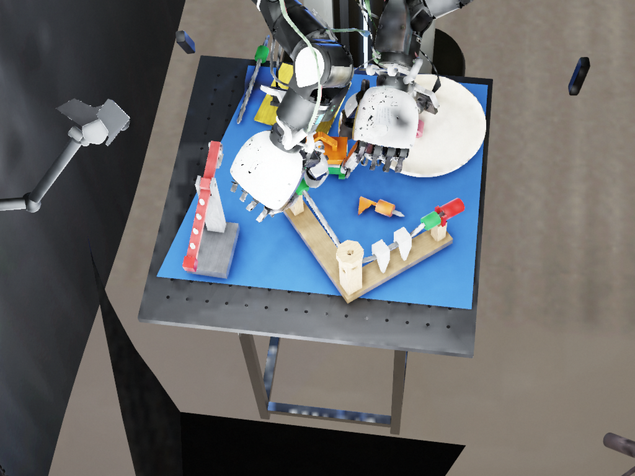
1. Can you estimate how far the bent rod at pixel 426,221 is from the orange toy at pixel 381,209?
11 cm
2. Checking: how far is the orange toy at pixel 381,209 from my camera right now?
162 cm
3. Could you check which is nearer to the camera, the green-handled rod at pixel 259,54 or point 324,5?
the green-handled rod at pixel 259,54
